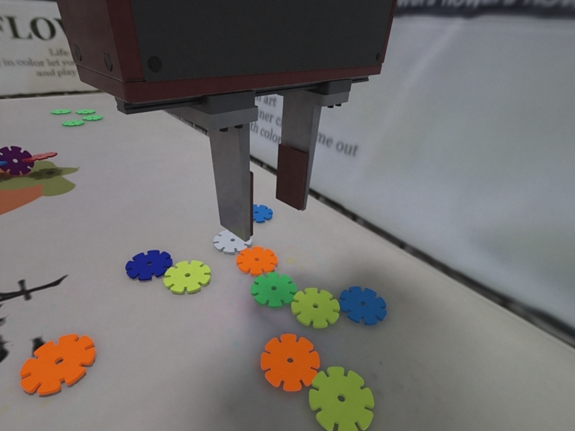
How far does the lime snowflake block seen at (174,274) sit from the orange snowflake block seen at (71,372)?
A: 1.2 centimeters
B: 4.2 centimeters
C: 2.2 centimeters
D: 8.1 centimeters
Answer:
D
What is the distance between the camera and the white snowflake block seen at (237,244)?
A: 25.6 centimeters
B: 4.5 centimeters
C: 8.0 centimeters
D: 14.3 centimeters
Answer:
A
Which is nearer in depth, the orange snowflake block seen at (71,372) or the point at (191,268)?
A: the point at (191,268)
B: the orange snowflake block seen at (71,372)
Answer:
B
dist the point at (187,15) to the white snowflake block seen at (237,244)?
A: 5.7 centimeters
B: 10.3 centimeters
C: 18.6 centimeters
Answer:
C
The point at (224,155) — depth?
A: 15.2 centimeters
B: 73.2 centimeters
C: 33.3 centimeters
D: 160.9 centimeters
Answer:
A
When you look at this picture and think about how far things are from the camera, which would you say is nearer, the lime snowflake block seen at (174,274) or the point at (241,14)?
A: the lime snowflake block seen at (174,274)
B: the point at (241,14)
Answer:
B
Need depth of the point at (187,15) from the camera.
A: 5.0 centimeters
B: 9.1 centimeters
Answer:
B
